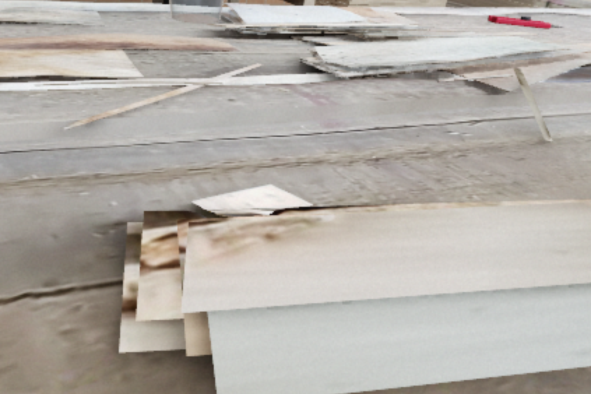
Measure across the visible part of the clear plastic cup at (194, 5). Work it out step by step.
Physical size ~ 10.8 cm
Edges: (170, 5), (222, 5)
Size in pixels = 222 - 170 = 52 px
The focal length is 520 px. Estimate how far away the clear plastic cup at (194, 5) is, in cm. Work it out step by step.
Depth = focal length * physical size / size in pixels = 520 * 10.8 / 52 = 108.0 cm
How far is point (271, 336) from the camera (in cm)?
23.9
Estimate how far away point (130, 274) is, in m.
0.304
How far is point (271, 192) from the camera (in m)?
0.410
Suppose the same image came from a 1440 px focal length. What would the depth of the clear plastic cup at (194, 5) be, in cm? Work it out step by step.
Depth = focal length * physical size / size in pixels = 1440 * 10.8 / 52 = 299.1 cm
